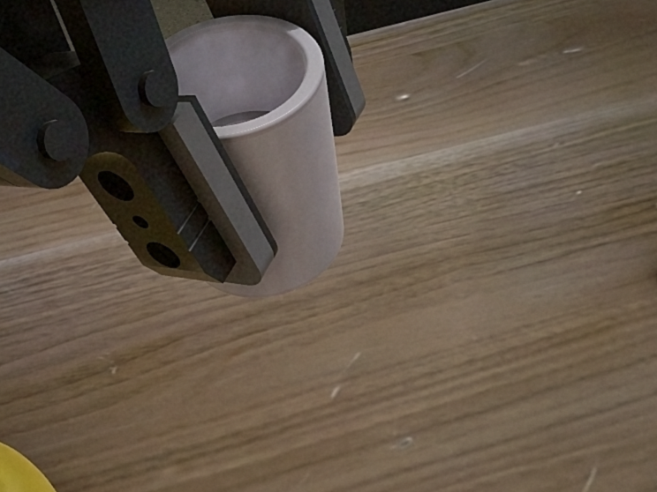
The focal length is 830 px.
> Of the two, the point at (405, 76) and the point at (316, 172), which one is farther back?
The point at (405, 76).
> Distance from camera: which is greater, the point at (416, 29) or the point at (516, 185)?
The point at (416, 29).
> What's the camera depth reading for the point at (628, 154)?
39.5 cm.
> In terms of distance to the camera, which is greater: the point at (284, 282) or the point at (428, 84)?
The point at (428, 84).
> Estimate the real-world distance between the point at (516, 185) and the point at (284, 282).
24.7 cm.
